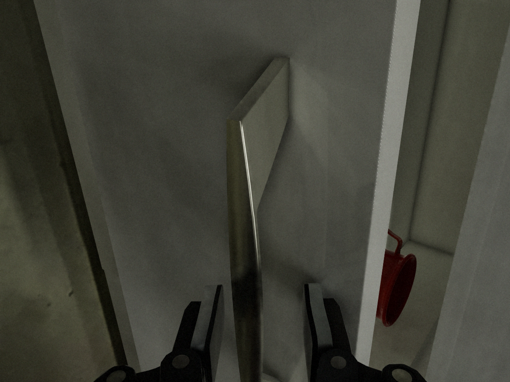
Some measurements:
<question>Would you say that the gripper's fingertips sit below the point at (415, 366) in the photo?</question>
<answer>No</answer>
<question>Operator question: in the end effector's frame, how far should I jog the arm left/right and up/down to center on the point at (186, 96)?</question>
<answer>Left by 3.4 cm and up by 7.6 cm</answer>
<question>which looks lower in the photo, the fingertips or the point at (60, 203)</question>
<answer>The fingertips</answer>
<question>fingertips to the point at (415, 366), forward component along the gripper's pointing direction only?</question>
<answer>About 24.2 cm</answer>
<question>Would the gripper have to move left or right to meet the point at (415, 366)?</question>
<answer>Right</answer>
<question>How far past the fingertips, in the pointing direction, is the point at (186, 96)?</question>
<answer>About 4.3 cm</answer>
